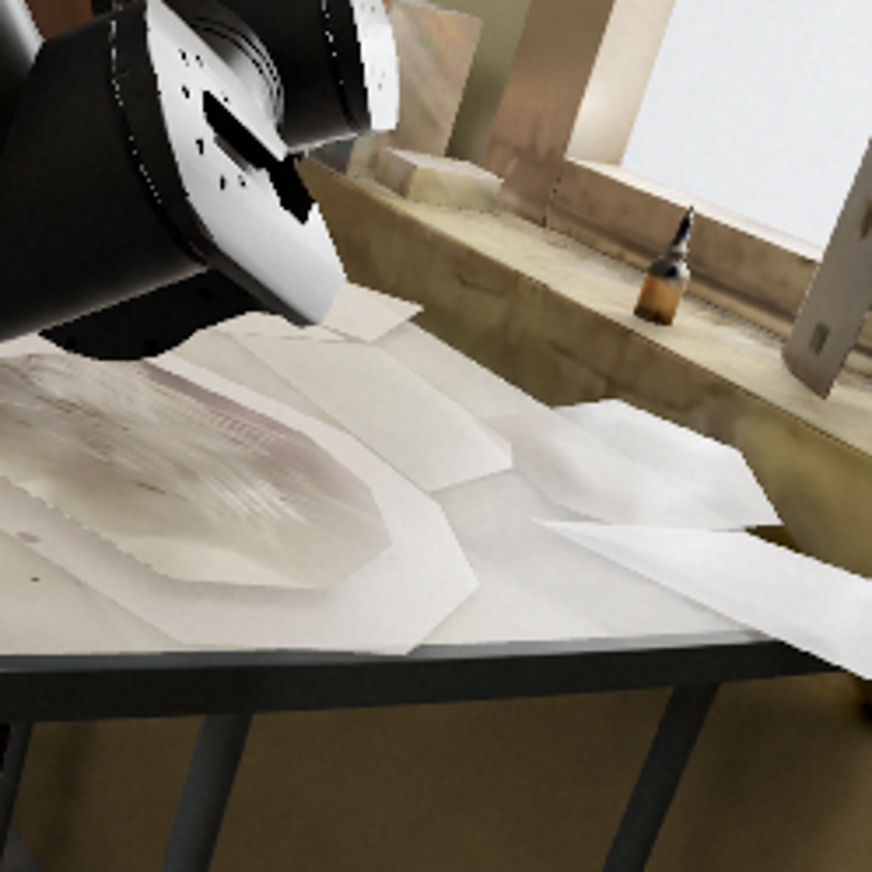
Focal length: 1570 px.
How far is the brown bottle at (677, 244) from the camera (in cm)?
114.0
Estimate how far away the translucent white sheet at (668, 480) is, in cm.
96.1
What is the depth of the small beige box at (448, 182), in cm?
143.0
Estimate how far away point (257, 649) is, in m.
0.647
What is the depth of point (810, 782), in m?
0.979
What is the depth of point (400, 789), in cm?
132.2
